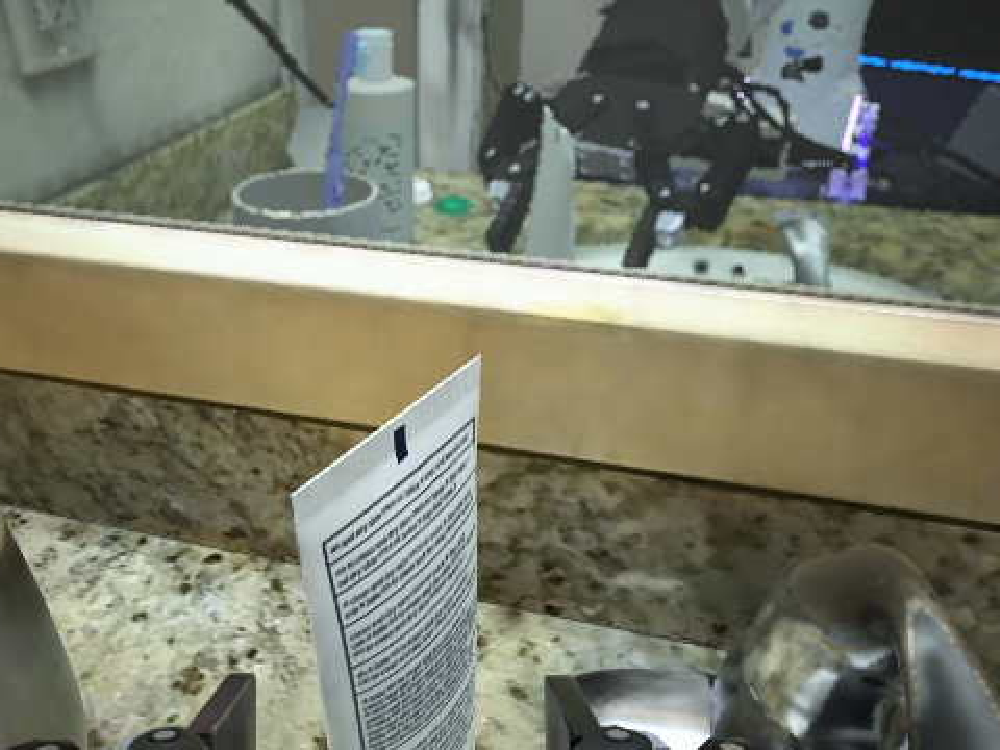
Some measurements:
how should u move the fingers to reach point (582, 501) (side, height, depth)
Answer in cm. right: 6.2 centimetres, up: 4.0 centimetres, forward: 9.9 centimetres
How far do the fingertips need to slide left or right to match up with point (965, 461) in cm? right: 17.1 centimetres
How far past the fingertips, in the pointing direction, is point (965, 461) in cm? 5.2 centimetres
